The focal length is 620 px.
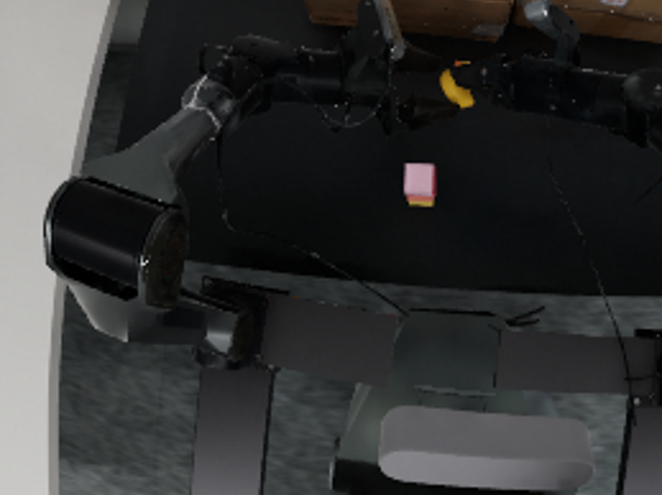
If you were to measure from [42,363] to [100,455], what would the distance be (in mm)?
948

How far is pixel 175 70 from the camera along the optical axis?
96.9 centimetres

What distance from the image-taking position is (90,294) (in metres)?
0.436

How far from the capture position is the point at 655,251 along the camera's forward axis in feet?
2.778

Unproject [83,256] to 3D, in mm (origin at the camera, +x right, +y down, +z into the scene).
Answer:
(-175, 12, 418)

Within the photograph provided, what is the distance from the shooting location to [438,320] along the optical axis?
3.216 ft

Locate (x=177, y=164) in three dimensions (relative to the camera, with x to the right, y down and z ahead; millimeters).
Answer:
(-117, -59, 460)

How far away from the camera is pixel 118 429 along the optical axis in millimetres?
1714

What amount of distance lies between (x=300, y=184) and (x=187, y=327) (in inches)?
15.41

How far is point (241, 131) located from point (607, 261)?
0.587 m

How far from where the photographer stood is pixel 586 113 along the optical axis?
56.5 centimetres

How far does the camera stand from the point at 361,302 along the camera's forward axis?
165.0cm

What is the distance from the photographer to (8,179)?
3.080ft

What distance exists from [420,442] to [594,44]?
84.8 cm

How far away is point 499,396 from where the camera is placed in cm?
95.8

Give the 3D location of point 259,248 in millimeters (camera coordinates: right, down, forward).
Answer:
(-106, 3, 927)
